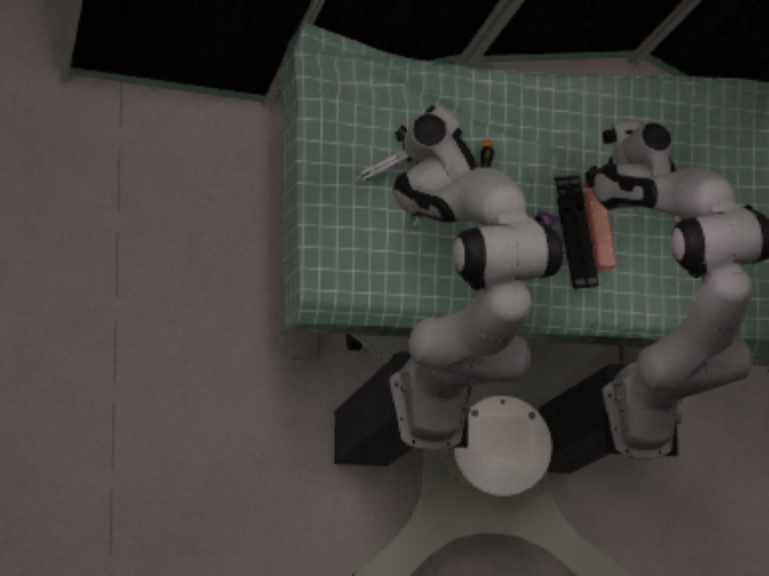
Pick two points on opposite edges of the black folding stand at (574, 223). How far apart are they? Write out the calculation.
True size ≈ 26.4 cm
Endpoints: (566, 178), (586, 287)
Size in pixels = √((586 - 566)² + (287 - 178)²) = 111 px
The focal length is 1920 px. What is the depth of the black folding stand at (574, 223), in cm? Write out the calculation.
Distance = focal length · true size / size in pixels = 1920 · 26.4 / 111 = 456.6 cm
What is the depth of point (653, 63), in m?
5.419
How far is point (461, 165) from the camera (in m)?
4.021
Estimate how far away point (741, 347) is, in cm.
411.4
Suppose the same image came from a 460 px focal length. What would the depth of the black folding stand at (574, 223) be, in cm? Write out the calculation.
Distance = focal length · true size / size in pixels = 460 · 26.4 / 111 = 109.4 cm
